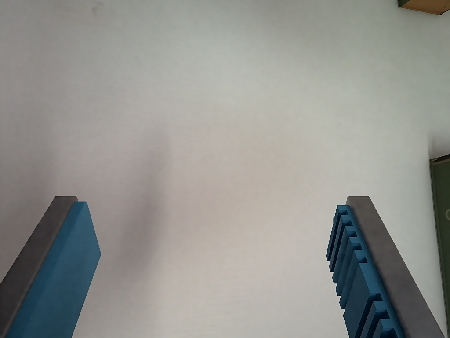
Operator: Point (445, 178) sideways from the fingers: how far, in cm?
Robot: Close to 21.2 centimetres to the right.
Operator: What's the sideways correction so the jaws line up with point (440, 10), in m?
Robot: Approximately 0.247 metres to the right.
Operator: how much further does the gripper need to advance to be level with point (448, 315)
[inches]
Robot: 4.9 inches along the approach axis.
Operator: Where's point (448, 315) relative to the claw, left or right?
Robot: From what I can see, right.
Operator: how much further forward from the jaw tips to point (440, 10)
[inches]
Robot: Around 14.6 inches forward.
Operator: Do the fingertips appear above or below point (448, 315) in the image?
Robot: In the image, the fingertips are above point (448, 315).
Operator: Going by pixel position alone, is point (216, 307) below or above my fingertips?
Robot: In the camera image, point (216, 307) is below the fingertips.
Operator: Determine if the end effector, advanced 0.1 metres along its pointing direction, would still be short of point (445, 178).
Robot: Yes
